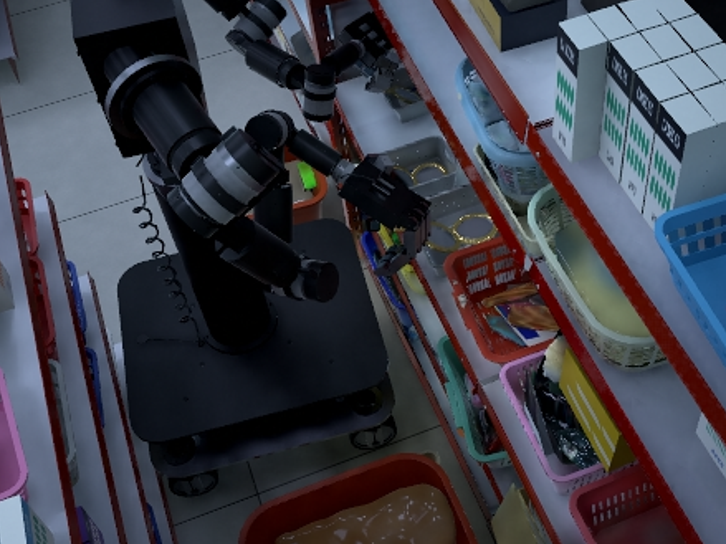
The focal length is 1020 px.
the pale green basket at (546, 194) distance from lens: 1.66 metres.
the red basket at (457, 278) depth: 2.03 metres.
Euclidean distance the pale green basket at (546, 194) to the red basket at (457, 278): 0.41 metres.
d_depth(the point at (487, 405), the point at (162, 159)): 0.32 metres.
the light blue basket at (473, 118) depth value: 1.69 metres.
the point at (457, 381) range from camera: 2.24 metres.
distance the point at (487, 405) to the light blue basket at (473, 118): 0.59 metres.
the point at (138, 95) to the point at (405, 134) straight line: 0.91 metres.
